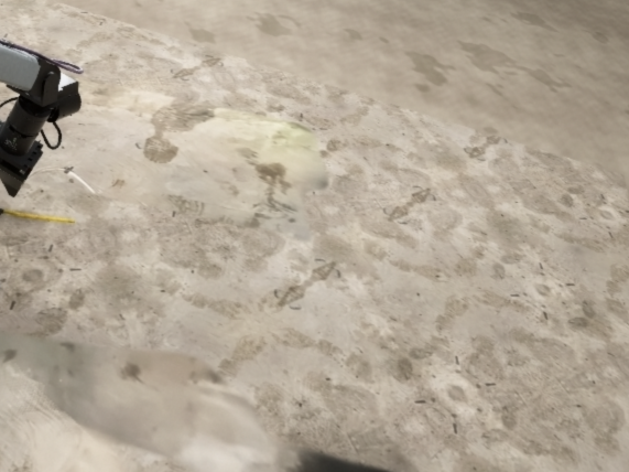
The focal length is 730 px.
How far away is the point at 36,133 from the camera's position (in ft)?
3.972

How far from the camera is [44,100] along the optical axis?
115.2 centimetres

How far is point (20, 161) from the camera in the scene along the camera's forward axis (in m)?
1.228

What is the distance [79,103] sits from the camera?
1.265 m

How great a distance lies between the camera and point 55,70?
115.1 cm

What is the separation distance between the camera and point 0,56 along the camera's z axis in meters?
1.032

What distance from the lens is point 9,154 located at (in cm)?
122.0

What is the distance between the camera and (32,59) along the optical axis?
3.587 feet

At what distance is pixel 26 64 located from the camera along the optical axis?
108.6cm
